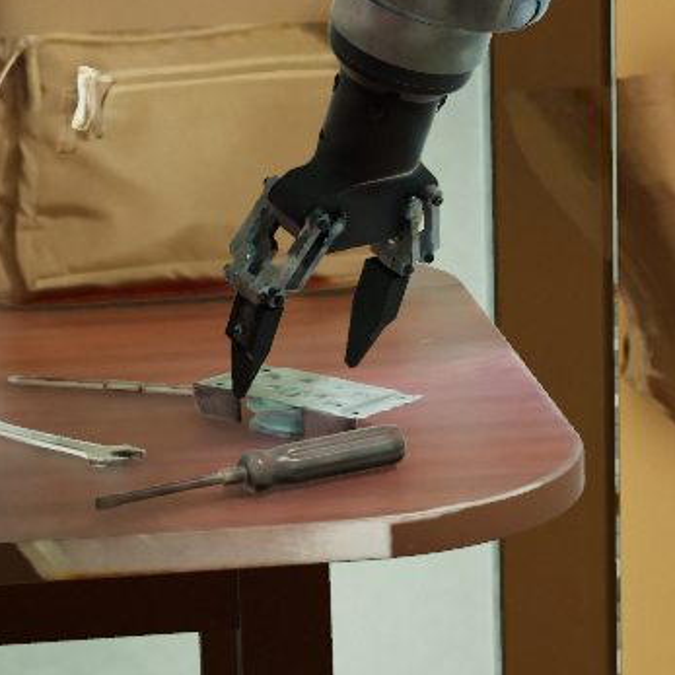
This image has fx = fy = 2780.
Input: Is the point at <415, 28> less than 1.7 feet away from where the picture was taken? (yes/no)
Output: No.
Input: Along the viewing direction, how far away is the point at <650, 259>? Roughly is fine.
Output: 6 feet.
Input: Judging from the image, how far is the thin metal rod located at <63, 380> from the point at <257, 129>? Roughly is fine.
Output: 1 foot.
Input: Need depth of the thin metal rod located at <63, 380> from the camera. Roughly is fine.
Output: 5 feet.
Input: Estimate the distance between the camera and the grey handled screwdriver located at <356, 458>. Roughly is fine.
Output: 4 feet.
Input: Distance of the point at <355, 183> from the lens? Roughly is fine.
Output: 4 feet.
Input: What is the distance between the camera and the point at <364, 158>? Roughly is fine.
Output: 4 feet.
